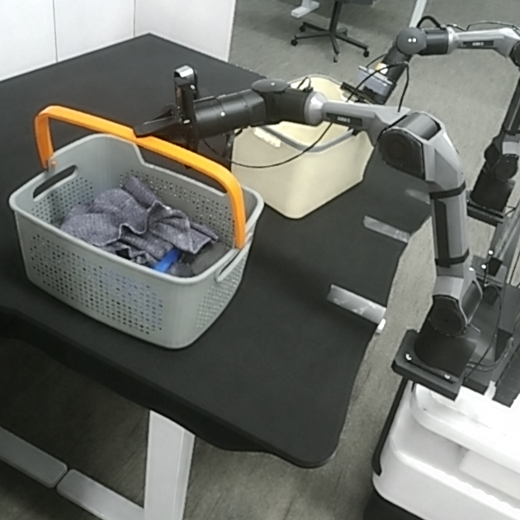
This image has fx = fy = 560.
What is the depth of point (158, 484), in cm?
118.3
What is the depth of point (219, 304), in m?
0.97
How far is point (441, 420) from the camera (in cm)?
113.8
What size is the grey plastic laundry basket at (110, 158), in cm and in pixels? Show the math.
Actual span ~ 39.5 cm
Opposite edges: (16, 190), (242, 272)
Apparent span = sqrt((242 - 16)**2 + (272 - 190)**2) = 240 px
